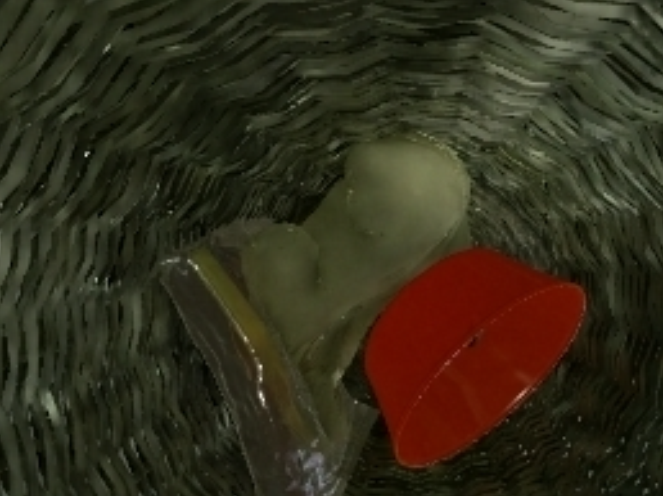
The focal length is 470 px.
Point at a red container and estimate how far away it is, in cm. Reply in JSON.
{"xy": [533, 332], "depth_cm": 26.9}
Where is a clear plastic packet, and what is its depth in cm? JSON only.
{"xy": [278, 448], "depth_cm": 20.4}
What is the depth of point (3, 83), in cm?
10.5
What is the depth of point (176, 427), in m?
0.204
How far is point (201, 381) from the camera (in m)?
0.231
